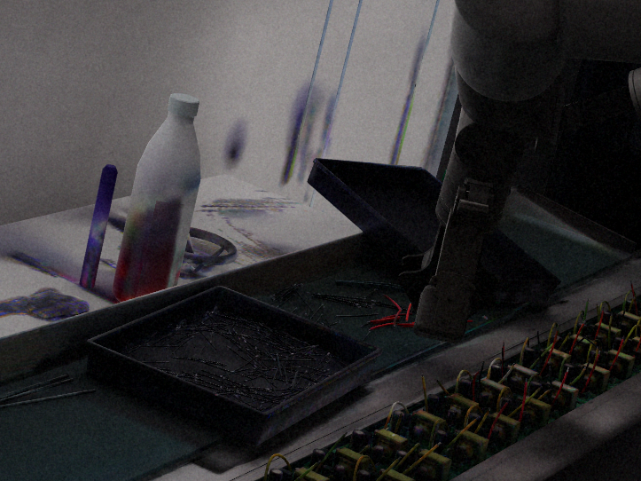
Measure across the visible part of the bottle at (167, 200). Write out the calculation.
Real size ≈ 6.5 cm
Endpoints: (131, 193), (194, 206)
Size in the image = √((194 - 131)² + (206 - 193)²) = 64 px
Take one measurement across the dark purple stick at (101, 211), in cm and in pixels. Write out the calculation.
Real size ≈ 13.1 cm
Endpoints: (86, 287), (111, 165)
Size in the image = √((111 - 86)² + (287 - 165)²) = 125 px
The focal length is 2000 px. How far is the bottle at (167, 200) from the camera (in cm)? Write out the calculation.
Depth = focal length · real size / size in the image = 2000 · 6.5 / 64 = 203.1 cm
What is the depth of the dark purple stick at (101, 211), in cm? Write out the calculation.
Depth = focal length · real size / size in the image = 2000 · 13.1 / 125 = 209.6 cm
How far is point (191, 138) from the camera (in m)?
1.981
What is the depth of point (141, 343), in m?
1.691
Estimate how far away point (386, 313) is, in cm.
193.0
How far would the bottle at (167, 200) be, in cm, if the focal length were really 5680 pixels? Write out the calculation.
Depth = focal length · real size / size in the image = 5680 · 6.5 / 64 = 576.9 cm
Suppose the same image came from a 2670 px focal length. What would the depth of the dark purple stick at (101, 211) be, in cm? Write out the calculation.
Depth = focal length · real size / size in the image = 2670 · 13.1 / 125 = 279.8 cm
